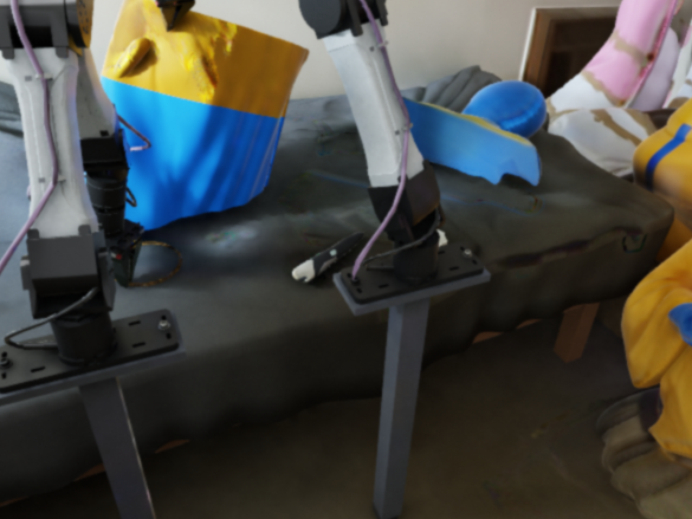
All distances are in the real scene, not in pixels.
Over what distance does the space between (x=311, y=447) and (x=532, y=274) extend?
0.600 m

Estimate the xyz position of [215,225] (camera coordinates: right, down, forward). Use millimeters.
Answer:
(-249, -66, 1217)

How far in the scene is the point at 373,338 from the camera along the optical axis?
1.103 m

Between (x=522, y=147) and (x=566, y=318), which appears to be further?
(x=566, y=318)

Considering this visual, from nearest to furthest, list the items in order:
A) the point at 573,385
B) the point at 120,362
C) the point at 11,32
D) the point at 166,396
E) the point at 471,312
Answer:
the point at 11,32, the point at 120,362, the point at 166,396, the point at 471,312, the point at 573,385

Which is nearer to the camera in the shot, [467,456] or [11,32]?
[11,32]

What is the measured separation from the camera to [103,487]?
1298 millimetres

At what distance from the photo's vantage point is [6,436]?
905 millimetres

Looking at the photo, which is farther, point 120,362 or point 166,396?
point 166,396

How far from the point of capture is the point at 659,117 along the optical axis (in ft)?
5.311

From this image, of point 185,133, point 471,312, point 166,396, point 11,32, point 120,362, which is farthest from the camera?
point 471,312

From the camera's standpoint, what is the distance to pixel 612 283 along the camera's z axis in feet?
4.547

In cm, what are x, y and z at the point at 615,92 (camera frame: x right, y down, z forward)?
(74.2, -45.9, 172.6)

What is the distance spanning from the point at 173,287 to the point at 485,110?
2.510ft

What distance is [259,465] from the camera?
1.348 meters

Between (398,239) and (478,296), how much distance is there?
1.420ft

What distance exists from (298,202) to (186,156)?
261 millimetres

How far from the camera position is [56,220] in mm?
674

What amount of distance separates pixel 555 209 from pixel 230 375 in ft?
2.414

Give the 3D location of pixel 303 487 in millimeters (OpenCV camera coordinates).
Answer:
(-87, 468, 1308)

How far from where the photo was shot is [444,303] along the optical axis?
1.146 meters

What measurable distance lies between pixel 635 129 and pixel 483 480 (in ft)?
3.160

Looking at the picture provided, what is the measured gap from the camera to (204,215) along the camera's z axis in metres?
1.245
